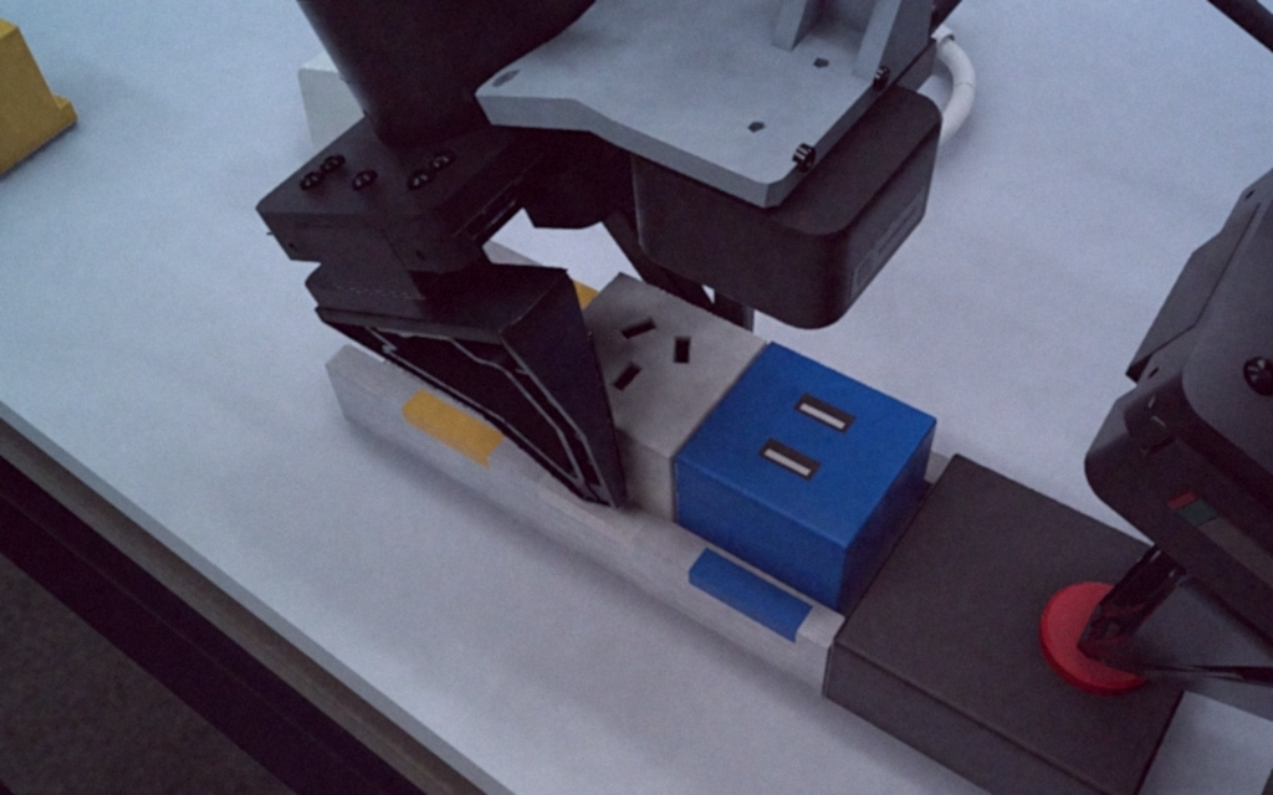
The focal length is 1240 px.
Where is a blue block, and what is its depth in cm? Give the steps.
Position in the image: (768, 462)
Edge pixels: (750, 565), (854, 378)
Span in pixels = sqrt((854 - 750)^2 + (565 - 378)^2) = 214 px
Real span: about 5.1 cm
Depth = focal length * real span / span in pixels = 1240 * 5.1 / 214 = 29.6 cm
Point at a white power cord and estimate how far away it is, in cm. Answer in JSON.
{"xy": [950, 116], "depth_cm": 41.6}
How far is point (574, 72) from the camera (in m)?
0.22
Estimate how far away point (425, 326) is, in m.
0.25
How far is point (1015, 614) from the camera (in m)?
0.28
